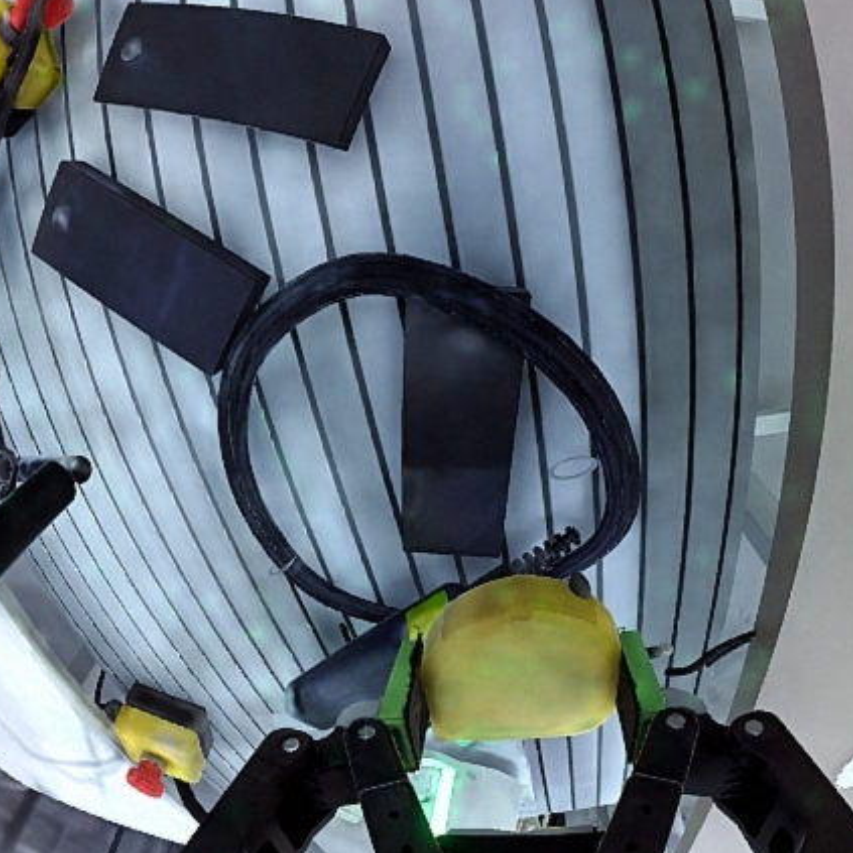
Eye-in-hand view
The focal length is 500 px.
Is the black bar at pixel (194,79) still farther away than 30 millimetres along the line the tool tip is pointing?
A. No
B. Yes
B
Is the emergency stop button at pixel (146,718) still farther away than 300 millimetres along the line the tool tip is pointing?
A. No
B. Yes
A
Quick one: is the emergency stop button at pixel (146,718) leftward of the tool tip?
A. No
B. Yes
B
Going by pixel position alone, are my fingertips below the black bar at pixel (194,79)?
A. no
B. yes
B
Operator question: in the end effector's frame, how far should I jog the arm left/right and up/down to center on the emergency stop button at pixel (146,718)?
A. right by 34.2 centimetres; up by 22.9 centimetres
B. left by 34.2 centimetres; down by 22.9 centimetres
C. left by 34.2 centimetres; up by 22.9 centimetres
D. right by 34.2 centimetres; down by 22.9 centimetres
B
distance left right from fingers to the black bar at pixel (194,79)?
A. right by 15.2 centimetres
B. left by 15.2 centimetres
B
